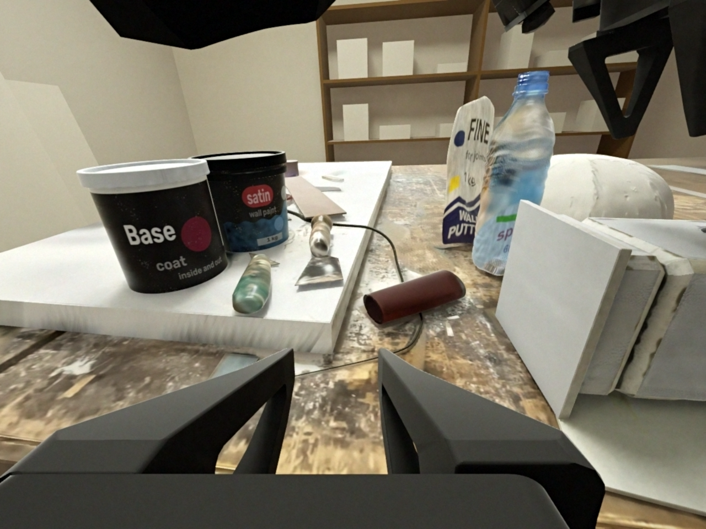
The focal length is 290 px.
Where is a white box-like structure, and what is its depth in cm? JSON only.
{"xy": [629, 288], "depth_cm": 16.6}
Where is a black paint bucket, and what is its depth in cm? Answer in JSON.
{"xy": [185, 228], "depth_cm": 29.5}
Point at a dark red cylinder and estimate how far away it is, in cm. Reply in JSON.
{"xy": [425, 298], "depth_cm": 30.3}
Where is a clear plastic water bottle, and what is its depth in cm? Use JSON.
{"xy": [511, 172], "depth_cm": 32.7}
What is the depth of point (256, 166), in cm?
35.3
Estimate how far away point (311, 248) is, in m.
0.363
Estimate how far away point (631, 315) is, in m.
0.172
